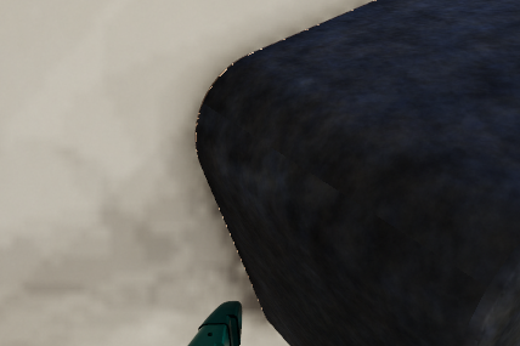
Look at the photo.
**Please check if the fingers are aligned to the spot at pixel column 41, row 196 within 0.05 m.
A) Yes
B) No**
B

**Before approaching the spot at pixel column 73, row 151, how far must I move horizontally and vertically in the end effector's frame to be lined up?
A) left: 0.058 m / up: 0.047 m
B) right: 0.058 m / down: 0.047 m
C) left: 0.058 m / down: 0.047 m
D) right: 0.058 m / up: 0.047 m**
A

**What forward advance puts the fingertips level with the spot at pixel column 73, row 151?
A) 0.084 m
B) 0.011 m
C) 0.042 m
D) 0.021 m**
B

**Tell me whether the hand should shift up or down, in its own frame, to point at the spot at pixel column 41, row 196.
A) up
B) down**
A

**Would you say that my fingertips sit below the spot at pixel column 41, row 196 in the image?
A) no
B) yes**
B

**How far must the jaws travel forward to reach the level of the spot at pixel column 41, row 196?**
0.005 m

